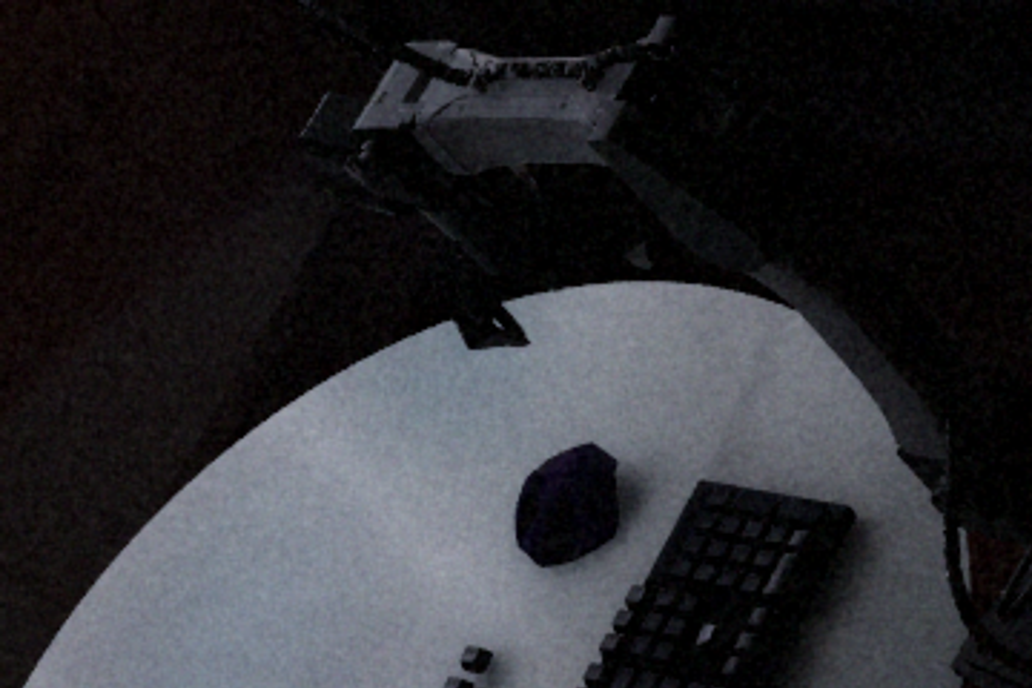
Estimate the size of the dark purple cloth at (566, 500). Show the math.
Physical span ≈ 8.1 cm
Opposite edges: (566, 450), (566, 564)
Apparent span = 564 - 450 = 114 px
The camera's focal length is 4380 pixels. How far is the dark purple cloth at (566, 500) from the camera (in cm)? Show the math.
Depth = focal length · physical span / apparent span = 4380 · 8.1 / 114 = 311.2 cm
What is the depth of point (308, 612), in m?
3.094
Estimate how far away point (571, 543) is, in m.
2.985
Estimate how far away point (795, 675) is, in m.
2.823
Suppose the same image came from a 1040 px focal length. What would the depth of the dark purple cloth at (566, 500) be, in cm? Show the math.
Depth = focal length · physical span / apparent span = 1040 · 8.1 / 114 = 73.9 cm
